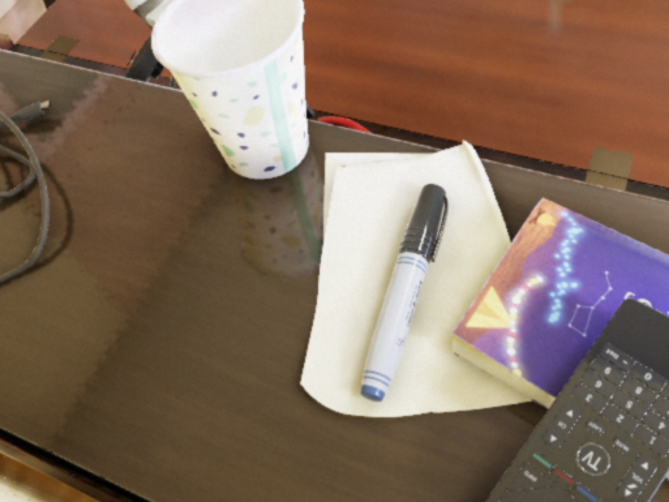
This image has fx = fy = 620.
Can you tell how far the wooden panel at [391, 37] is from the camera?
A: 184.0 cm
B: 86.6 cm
B
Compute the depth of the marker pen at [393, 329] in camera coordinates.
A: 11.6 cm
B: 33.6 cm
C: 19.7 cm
B
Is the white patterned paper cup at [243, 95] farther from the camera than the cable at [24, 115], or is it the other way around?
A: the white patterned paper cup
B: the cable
B
